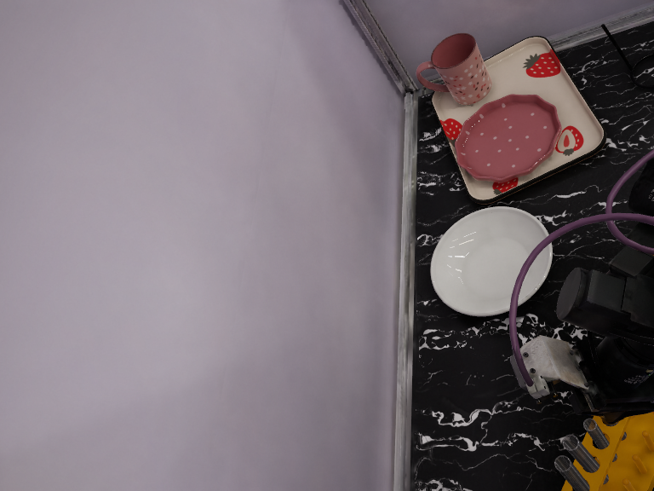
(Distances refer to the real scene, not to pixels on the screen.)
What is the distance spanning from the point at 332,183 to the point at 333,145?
80 mm

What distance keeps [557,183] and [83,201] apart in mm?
835

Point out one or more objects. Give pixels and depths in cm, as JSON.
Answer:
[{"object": "pink mug", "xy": [450, 62], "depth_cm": 135.8}, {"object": "pink round plate", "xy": [495, 129], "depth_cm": 128.5}, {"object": "clear glass tube", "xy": [582, 454], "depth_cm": 77.5}, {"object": "black tripod stand", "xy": [613, 42], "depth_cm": 115.3}]

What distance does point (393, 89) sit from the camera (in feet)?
5.038

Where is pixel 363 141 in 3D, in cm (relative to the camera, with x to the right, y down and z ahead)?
(7.1, -20.5, 129.9)

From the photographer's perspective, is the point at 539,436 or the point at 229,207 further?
the point at 539,436

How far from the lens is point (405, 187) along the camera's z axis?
136.1 centimetres

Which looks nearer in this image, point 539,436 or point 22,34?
point 22,34

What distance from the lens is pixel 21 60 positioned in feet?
1.984

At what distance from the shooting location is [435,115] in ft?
4.599

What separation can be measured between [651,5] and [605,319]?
0.920 metres

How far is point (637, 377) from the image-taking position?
0.688m

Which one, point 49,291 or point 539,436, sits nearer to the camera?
point 49,291

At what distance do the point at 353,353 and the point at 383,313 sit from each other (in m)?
0.160

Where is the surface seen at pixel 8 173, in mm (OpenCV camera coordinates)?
(-272, -62, 567)

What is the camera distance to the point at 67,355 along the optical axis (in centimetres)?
58.0

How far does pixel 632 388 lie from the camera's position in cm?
70.6

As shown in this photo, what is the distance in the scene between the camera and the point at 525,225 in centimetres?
112.5
